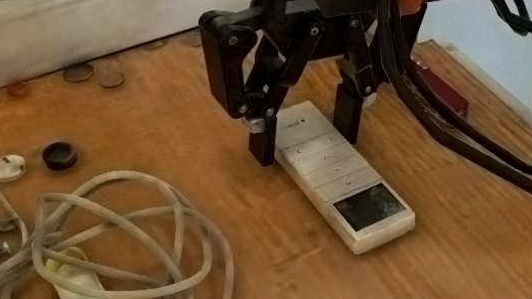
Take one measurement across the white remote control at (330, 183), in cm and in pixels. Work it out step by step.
True span ~ 4.4 cm
Edge pixels: (311, 201), (361, 156)
Span in pixels = sqrt((361 - 311)**2 + (201 - 156)**2) = 67 px
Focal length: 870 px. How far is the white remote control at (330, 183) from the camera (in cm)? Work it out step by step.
Depth = focal length * true span / span in pixels = 870 * 4.4 / 67 = 57.1 cm
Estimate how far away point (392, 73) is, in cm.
36.7
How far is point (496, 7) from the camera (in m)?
0.432
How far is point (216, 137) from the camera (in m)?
0.591
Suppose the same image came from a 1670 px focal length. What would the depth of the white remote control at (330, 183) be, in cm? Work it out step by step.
Depth = focal length * true span / span in pixels = 1670 * 4.4 / 67 = 109.7 cm
